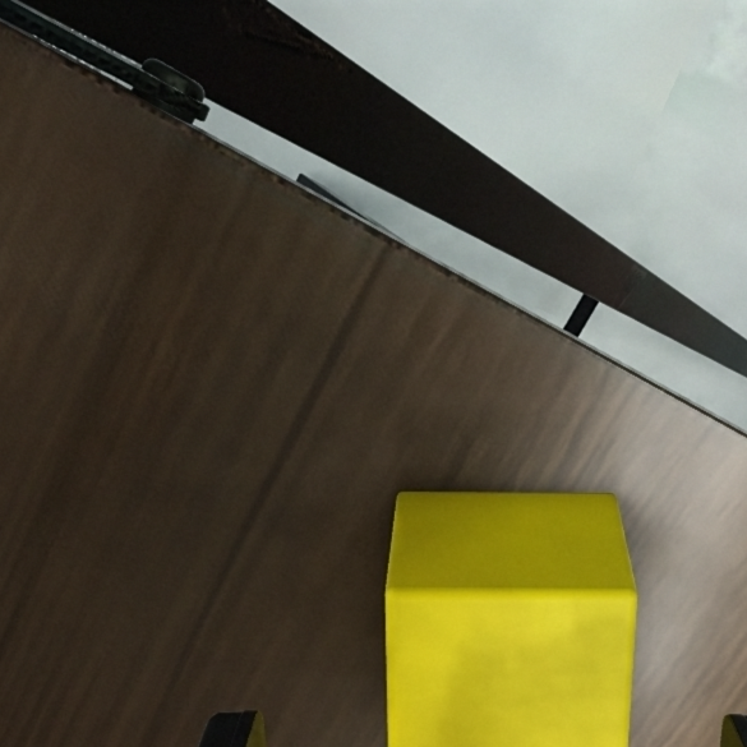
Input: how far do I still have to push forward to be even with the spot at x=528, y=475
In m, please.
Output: 0.06
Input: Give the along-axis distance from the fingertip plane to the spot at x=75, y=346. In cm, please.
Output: 6
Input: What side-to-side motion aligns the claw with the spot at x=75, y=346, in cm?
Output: left 7
